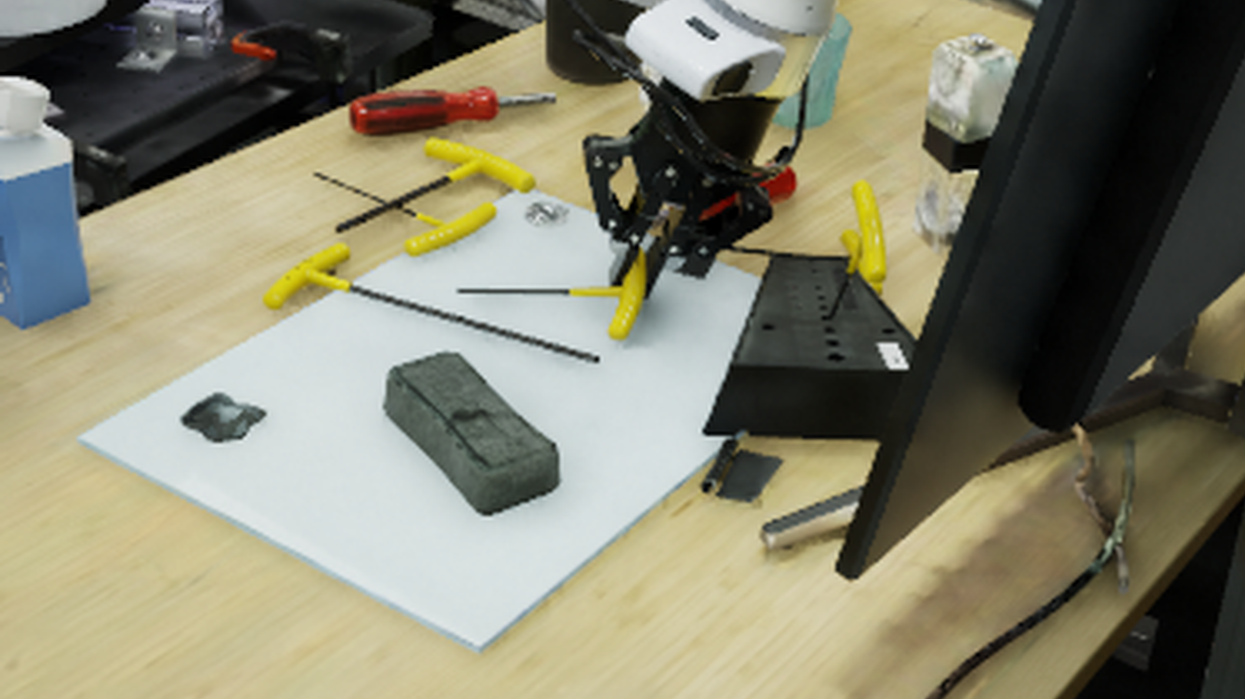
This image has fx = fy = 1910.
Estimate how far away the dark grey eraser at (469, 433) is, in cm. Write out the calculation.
True size ~ 5.4 cm
Opposite edges: (438, 465), (504, 399)
Apparent size = sqrt((504 - 438)**2 + (465 - 399)**2) = 93 px
Distance from the camera = focal length * true size / apparent size = 1910 * 5.4 / 93 = 110.9 cm
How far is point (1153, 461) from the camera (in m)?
1.18
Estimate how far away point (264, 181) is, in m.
1.39
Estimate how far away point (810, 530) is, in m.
1.07
